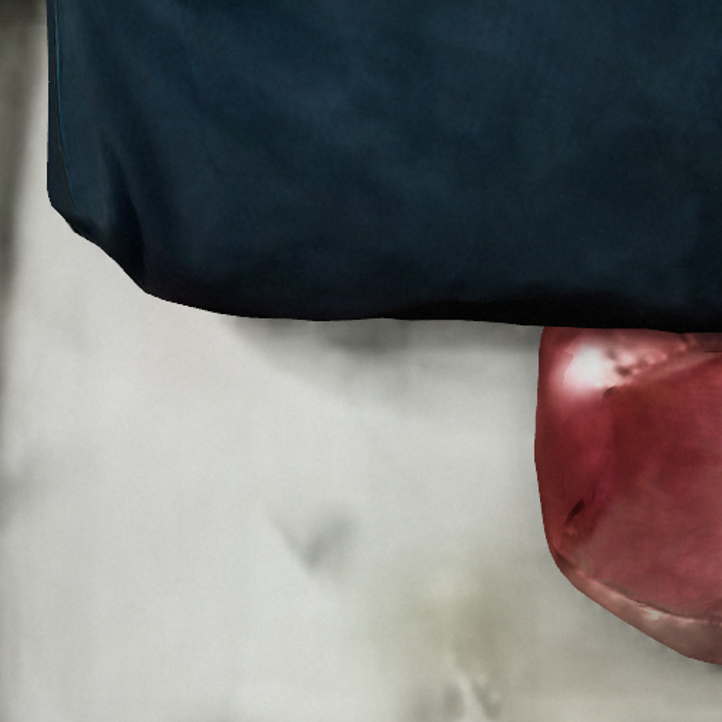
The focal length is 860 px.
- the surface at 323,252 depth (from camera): 16 cm
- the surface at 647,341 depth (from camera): 18 cm
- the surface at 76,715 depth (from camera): 19 cm
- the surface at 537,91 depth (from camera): 13 cm
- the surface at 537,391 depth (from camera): 21 cm
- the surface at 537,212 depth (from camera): 15 cm
